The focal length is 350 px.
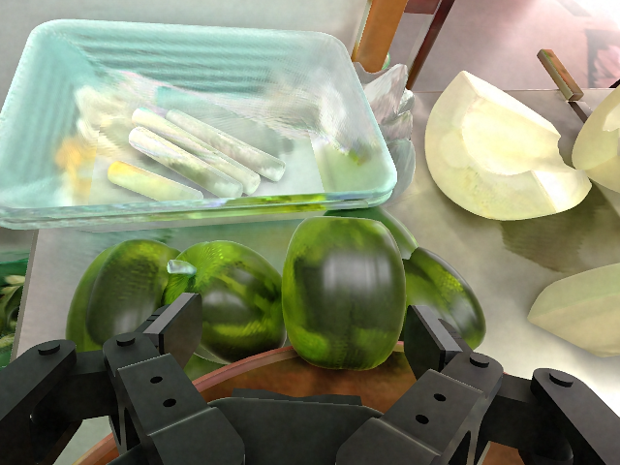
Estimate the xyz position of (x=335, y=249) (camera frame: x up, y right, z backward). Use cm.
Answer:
(-1.0, 1.5, -20.7)

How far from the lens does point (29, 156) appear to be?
0.278 metres

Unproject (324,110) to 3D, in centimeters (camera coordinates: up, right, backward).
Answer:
(14.8, 1.7, -42.1)

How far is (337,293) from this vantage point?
7.99 inches

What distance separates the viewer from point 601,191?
49.4cm

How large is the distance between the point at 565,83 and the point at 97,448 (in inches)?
30.82

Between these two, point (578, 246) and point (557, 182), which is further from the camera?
point (578, 246)

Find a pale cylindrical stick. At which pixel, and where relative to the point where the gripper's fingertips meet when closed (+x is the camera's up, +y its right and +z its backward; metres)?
(139, 136), offset (0.135, -0.174, -0.201)

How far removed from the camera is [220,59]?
1.287ft

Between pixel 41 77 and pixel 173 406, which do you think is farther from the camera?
pixel 41 77

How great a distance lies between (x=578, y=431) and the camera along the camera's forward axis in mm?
75

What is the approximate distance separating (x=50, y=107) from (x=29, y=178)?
89 mm

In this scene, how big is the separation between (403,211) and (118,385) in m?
0.373

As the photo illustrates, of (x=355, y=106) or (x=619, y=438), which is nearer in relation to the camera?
(x=619, y=438)

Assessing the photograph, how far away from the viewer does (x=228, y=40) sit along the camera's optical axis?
1.259ft

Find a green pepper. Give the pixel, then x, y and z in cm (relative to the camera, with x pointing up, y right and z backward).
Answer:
(350,266), at (-2.1, 2.4, -20.8)

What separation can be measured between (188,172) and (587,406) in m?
0.338

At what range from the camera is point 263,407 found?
0.253ft

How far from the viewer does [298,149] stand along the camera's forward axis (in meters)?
0.414
